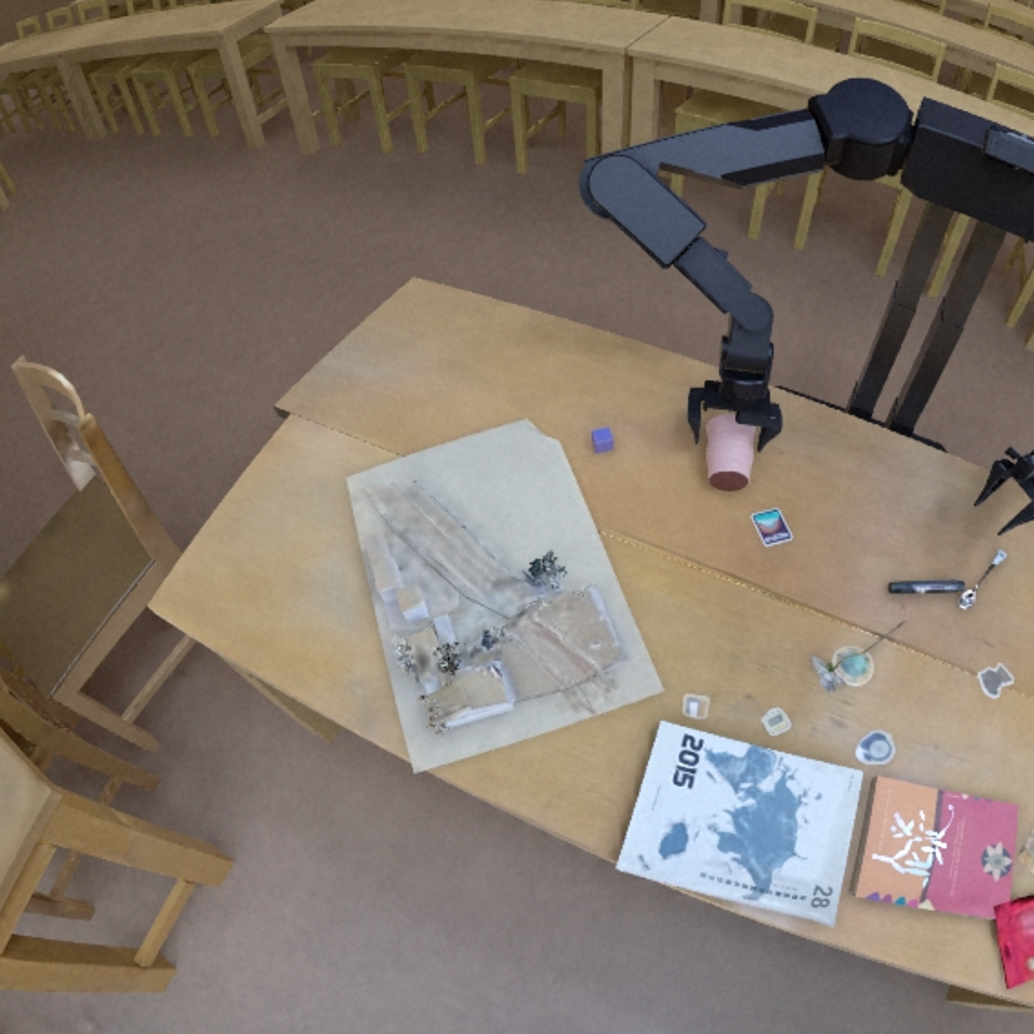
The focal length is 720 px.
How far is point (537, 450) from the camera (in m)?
1.165
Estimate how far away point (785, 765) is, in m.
0.875
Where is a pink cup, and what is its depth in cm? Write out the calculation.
Location: (734, 448)
Edge pixels: (730, 413), (730, 491)
Apparent size = 491 − 413 = 78 px
Physical size ≈ 12.3 cm
Depth = focal length × physical size / apparent size = 720 × 12.3 / 78 = 113.5 cm
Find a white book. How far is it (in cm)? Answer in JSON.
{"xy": [781, 810], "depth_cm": 84.3}
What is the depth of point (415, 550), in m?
1.058
